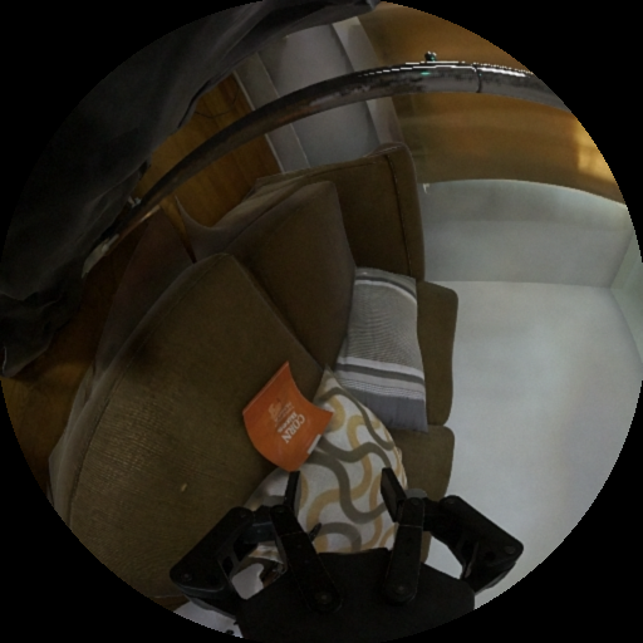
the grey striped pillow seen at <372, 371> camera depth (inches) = 23.9
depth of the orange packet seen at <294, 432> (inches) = 12.6
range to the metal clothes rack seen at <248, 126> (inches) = 4.6
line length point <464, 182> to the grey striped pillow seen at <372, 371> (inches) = 42.8
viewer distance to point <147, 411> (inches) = 6.5
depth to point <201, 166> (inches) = 6.0
